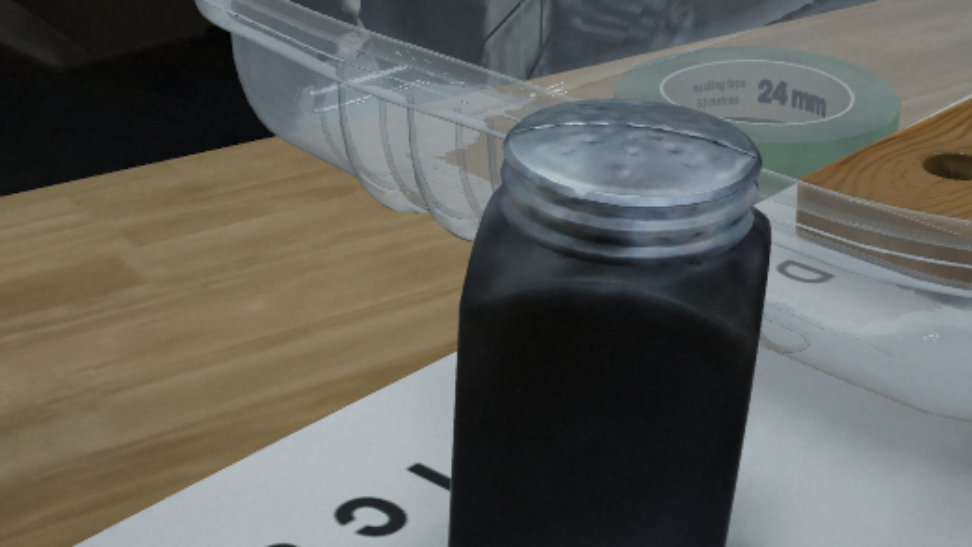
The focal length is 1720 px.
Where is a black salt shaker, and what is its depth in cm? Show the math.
Pixel: (636, 261)
Endpoints: (457, 363), (750, 400)
Size in the image = sqrt((750 - 457)^2 + (400 - 363)^2) = 295 px
Physical size ≈ 3.4 cm
Depth = focal length * physical size / size in the image = 1720 * 3.4 / 295 = 19.8 cm
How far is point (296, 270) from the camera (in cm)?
57.3
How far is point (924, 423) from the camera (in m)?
0.278
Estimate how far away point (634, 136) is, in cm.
19.8
